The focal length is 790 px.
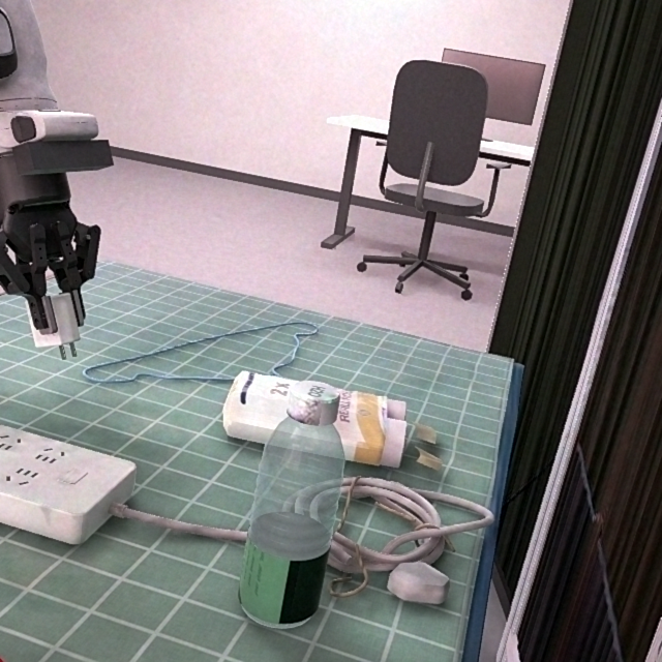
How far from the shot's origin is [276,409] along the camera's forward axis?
2.493 ft

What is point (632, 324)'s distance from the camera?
3.518ft

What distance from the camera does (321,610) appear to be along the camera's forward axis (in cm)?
55.8

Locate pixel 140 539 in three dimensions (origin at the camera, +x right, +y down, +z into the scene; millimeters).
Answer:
(-146, 160, 602)

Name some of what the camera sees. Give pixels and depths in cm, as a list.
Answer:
- white charger (64, 302): 79.0 cm
- power strip cable (187, 529): 61.3 cm
- clear plastic bottle (280, 536): 50.7 cm
- white power strip (47, 488): 59.4 cm

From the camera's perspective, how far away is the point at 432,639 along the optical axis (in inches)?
21.58

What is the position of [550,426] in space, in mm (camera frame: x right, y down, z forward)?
(396, 172, 1417)

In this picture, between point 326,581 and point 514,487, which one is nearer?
point 326,581

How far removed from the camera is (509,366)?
112.4 cm

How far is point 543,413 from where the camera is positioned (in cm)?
146.4

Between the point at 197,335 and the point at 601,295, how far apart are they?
2.144ft

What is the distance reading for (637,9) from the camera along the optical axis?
1281mm

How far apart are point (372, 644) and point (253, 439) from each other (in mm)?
278

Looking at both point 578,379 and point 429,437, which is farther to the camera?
point 578,379

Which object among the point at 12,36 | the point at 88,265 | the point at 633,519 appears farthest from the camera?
the point at 633,519

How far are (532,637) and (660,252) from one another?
2.166ft

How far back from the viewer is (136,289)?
3.883 ft

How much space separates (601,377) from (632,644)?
438mm
